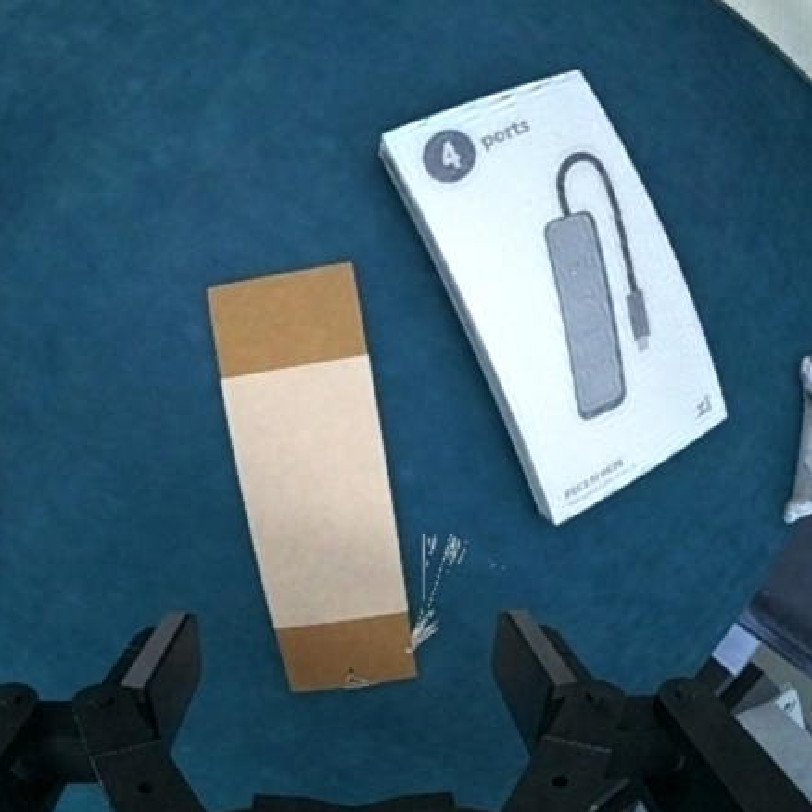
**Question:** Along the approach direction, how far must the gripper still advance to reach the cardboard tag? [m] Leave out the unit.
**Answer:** 0.10

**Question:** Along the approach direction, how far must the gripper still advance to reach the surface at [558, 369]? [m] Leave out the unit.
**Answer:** 0.08

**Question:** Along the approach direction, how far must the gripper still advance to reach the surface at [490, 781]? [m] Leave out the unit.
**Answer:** 0.11

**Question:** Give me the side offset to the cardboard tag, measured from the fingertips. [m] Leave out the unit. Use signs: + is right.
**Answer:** -0.01

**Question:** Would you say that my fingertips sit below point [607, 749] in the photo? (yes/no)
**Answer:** No.

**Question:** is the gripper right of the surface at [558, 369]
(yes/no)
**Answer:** No.

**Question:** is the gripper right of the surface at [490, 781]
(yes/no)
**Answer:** No.

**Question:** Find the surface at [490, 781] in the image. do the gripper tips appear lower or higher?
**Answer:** Higher.

